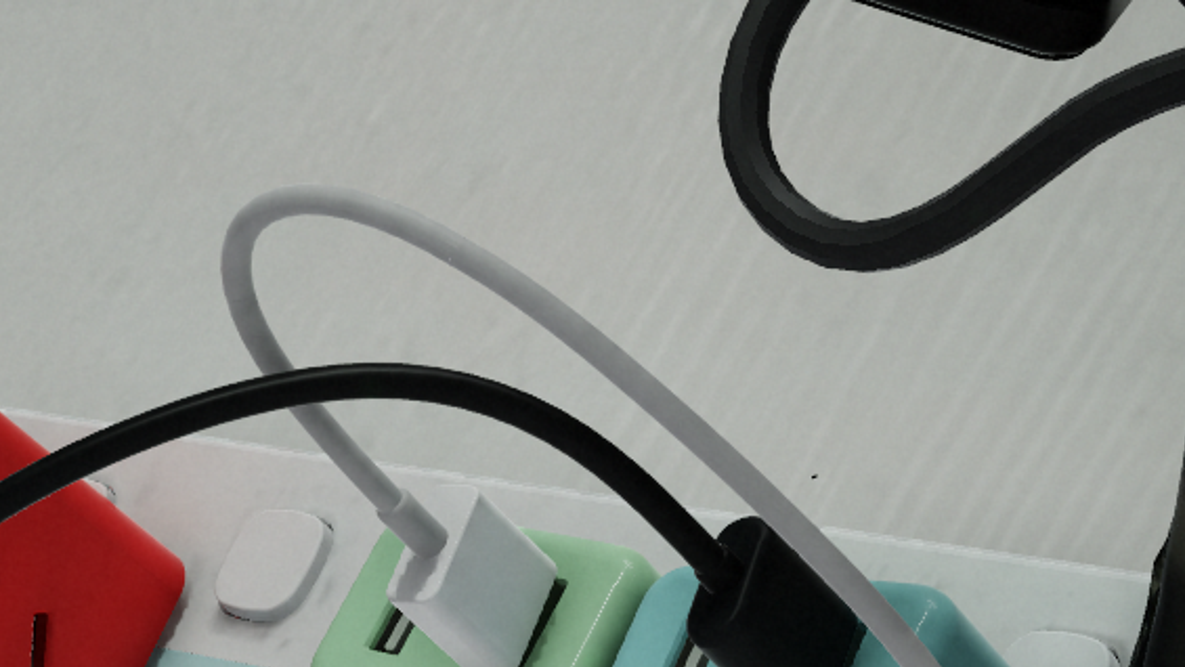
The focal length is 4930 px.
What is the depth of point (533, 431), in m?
0.482
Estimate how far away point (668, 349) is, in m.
0.657
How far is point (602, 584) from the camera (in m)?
0.529
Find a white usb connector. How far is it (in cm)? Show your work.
Position in the image: (475, 579)
Endpoints: (427, 635), (522, 532)
Size in the image = sqrt((522 - 427)^2 + (635 - 532)^2) = 140 px
Actual size ≈ 1.5 cm
Depth = focal length * actual size / size in the image = 4930 * 1.5 / 140 = 52.8 cm
